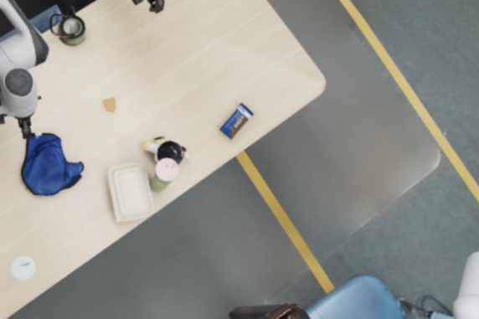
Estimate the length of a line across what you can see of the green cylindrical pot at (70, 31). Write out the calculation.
True size ~ 11.9 cm
Endpoints: (58, 14), (79, 44)
Size in pixels = sqrt((79 - 58)**2 + (44 - 14)**2) = 37 px
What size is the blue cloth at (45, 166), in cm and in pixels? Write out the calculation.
True size ~ 19.4 cm
Endpoints: (25, 144), (67, 189)
Size in pixels = sqrt((67 - 25)**2 + (189 - 144)**2) = 62 px
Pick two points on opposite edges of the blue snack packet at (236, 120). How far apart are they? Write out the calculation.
True size ~ 11.8 cm
Endpoints: (224, 134), (247, 108)
Size in pixels = sqrt((247 - 224)**2 + (134 - 108)**2) = 35 px
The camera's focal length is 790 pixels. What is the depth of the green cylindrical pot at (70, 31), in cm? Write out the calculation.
Depth = focal length * true size / size in pixels = 790 * 11.9 / 37 = 254.1 cm
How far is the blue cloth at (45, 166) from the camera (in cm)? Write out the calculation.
Depth = focal length * true size / size in pixels = 790 * 19.4 / 62 = 247.2 cm
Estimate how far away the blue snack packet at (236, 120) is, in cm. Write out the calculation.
Depth = focal length * true size / size in pixels = 790 * 11.8 / 35 = 266.3 cm
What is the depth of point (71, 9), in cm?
256.0
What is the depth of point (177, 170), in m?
2.345
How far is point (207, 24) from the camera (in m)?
2.683
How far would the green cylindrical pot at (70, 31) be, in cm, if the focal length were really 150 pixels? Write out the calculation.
Depth = focal length * true size / size in pixels = 150 * 11.9 / 37 = 48.2 cm
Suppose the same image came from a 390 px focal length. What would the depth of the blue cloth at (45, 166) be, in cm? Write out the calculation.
Depth = focal length * true size / size in pixels = 390 * 19.4 / 62 = 122.0 cm
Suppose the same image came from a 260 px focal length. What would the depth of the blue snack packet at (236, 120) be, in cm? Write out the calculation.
Depth = focal length * true size / size in pixels = 260 * 11.8 / 35 = 87.7 cm
